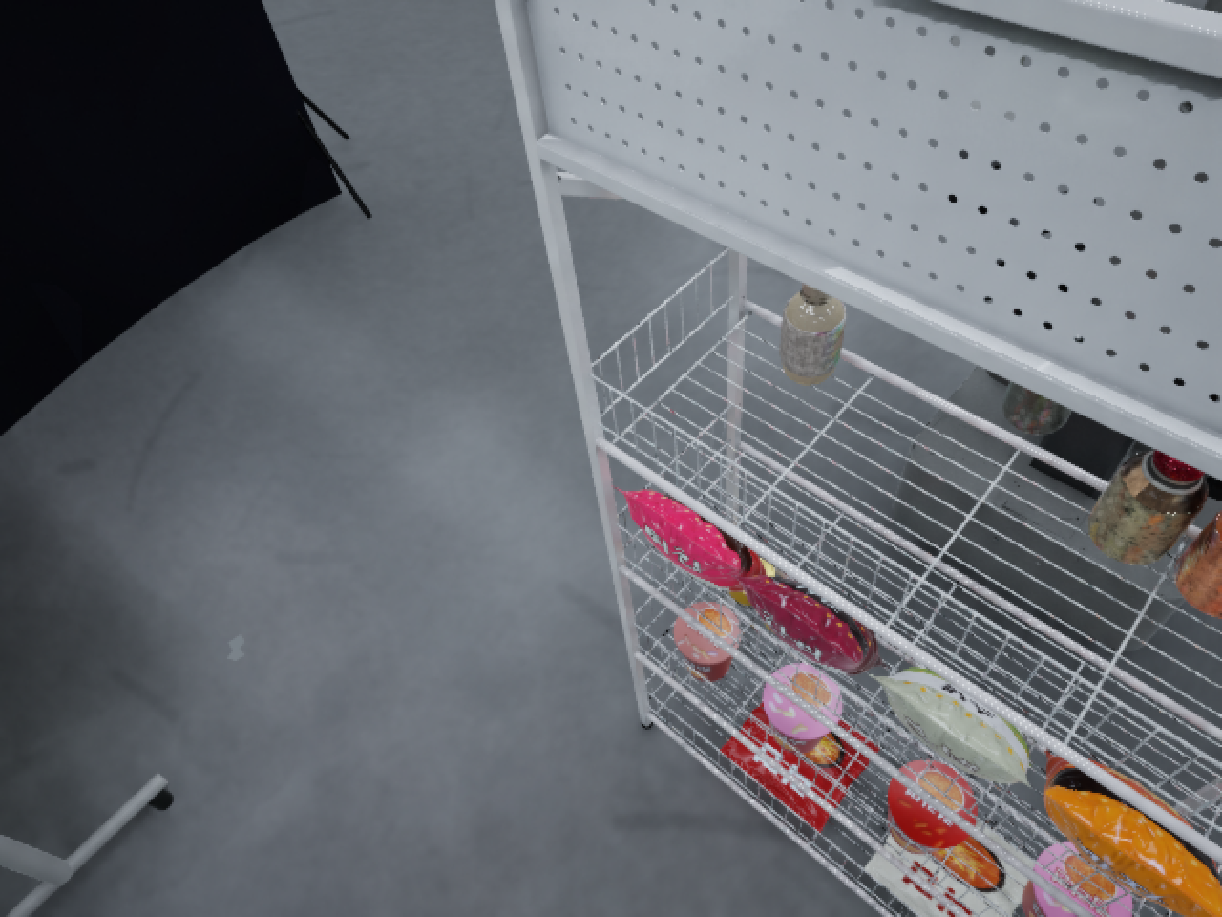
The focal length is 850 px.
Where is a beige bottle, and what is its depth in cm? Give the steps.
Location: (804, 335)
Endpoints: (781, 335), (841, 345)
Apparent size = √((841 - 781)² + (345 - 335)²) = 61 px
Physical size ≈ 6.2 cm
Distance from the camera = focal length · physical size / apparent size = 850 · 6.2 / 61 = 86.4 cm
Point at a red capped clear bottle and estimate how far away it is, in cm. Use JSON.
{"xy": [1138, 533], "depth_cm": 71.1}
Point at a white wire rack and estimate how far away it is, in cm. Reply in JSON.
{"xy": [1110, 37], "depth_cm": 31.8}
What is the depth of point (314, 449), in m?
2.064
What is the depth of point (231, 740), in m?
1.632
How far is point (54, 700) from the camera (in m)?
1.719
